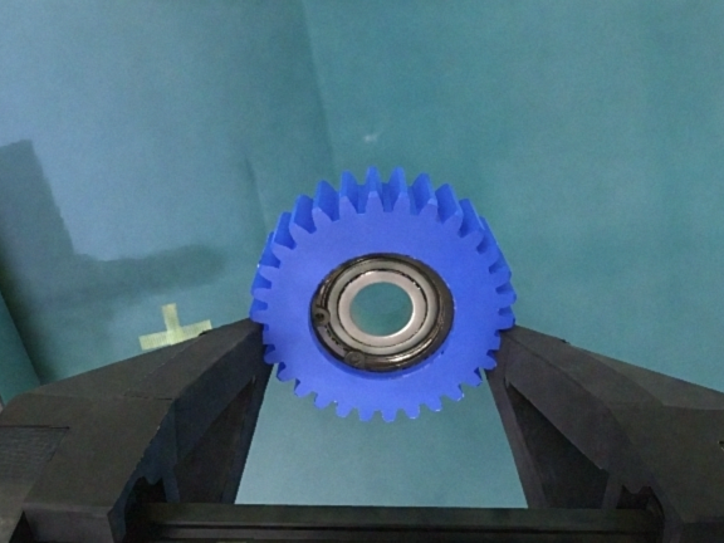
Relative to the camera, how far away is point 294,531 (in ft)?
0.279

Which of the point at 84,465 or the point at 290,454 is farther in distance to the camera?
the point at 290,454

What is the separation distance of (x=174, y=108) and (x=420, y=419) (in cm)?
14.5

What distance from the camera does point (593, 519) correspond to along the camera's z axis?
85mm

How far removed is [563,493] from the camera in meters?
0.122

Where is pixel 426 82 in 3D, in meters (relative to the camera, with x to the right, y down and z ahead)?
(0.023, -0.066, 0.211)

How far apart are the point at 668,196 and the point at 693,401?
15.0 centimetres

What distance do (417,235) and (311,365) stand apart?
0.043m

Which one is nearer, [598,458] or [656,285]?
[598,458]

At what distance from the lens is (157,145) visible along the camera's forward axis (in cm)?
21.0

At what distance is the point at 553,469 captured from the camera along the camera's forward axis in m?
0.127

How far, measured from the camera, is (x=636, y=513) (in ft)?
0.282

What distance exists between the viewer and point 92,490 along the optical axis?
75 millimetres

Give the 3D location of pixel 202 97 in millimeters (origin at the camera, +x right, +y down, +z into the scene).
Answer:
(-55, -60, 208)

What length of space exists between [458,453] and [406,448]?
2.0cm

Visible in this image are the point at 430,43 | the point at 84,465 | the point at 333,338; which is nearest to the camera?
the point at 84,465

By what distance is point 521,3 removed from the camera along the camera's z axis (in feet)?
0.685

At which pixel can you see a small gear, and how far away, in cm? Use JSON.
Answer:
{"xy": [312, 285], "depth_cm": 14.0}
